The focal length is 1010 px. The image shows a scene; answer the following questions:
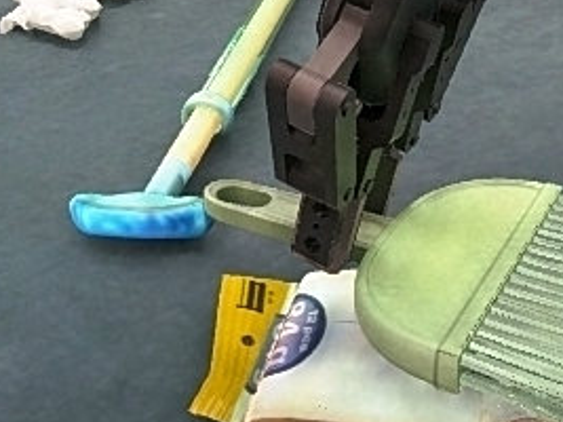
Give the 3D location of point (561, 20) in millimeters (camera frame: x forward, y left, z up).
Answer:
(752, -214, 145)

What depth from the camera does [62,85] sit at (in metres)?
0.694

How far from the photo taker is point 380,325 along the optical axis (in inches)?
12.92

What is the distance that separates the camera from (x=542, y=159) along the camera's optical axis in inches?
22.63

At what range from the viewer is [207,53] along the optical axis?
2.393ft

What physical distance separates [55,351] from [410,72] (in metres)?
0.222

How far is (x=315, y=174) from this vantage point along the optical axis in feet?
1.078

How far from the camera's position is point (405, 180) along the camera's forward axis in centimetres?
56.3

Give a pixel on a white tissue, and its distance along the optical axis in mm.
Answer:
[32,1], 772 mm

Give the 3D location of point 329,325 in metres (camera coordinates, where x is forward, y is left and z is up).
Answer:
(0.406, -0.019, -0.045)

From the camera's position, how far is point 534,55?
2.291 feet

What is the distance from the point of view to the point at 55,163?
60.0 centimetres

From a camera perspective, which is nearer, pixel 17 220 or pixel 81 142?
pixel 17 220

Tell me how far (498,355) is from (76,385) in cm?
19.6

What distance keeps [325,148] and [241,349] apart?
146 millimetres

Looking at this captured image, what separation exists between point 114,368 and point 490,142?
0.887 ft

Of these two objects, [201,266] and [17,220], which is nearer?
[201,266]
